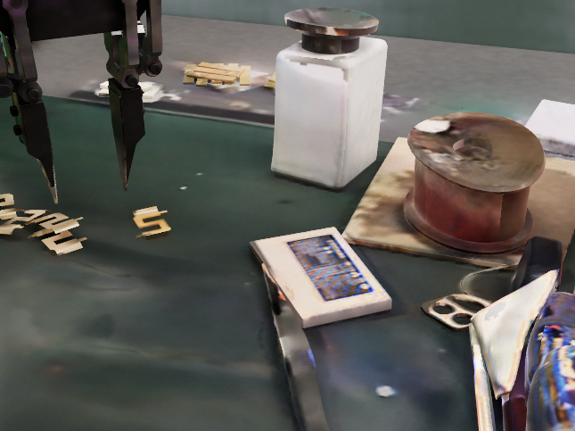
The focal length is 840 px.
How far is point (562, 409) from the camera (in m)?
0.29
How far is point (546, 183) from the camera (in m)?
0.51
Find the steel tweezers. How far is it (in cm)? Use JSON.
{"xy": [291, 361], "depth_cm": 35.6}
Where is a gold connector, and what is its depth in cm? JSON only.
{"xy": [142, 212], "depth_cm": 47.2}
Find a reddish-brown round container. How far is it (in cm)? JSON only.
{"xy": [460, 172], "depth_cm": 42.6}
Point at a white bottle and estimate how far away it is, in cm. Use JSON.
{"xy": [326, 134], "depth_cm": 48.9}
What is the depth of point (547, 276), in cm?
37.2
